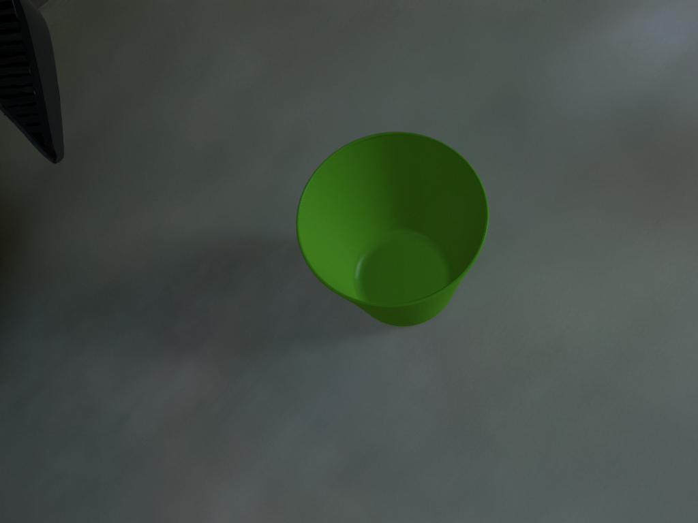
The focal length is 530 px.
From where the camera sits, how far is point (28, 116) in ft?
0.58

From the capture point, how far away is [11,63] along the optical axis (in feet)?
0.56

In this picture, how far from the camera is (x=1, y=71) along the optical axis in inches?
6.63

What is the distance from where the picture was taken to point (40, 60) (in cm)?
17.5

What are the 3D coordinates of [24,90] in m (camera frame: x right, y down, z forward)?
(-0.104, -0.055, 0.172)

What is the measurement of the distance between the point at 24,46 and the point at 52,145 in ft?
0.10

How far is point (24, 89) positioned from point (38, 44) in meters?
0.02

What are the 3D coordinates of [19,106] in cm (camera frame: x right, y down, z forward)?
(-10.6, -5.0, 17.2)

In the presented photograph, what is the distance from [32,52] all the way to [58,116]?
0.077ft

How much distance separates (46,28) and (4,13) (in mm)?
24

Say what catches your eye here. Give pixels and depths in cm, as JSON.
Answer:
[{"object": "green plastic cup", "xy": [391, 226], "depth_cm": 30.0}]

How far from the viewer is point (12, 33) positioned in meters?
0.17

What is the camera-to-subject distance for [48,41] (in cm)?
18.6

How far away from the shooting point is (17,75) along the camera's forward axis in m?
0.17

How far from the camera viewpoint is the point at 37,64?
171 mm
